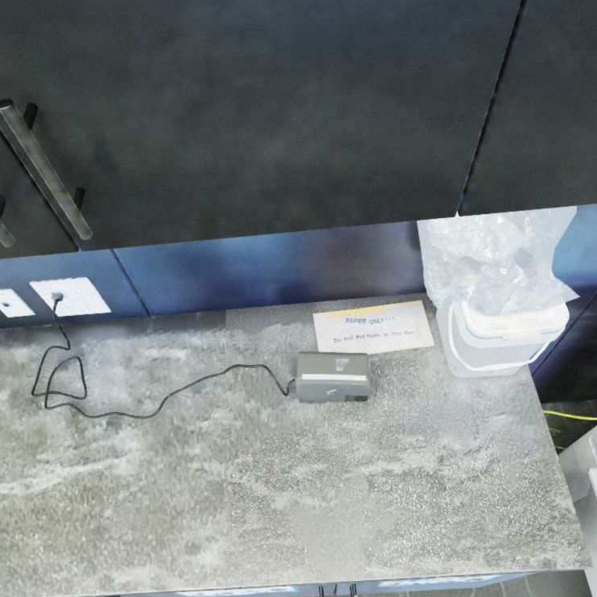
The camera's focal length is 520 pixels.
Estimate depth: pixel (540, 141). [inches] -> Somewhere near 19.9 inches.
Determine the distance from the bucket seen at (495, 350) to pixel (573, 52). [inches] -> ~27.4 inches
Compare pixel (573, 52) with pixel (345, 423): which one is closer to the camera? -> Pixel (573, 52).
Is the bucket seen at (495, 350) at less than 60 inches from the camera? True or false? -> true
How far away from the viewer does pixel (467, 489) sit, in inches? -> Maybe 41.4 inches.
Find the real distance, not the image one, between pixel (144, 254) and pixel (345, 423). [inches] -> It comes to 22.4 inches.
From where this photo was taken, how far away is pixel (313, 41), in inches? -> The depth is 15.9 inches.
Which of pixel (144, 254) or pixel (119, 149) is the shorter distance from the camera? -> The nearer one is pixel (119, 149).
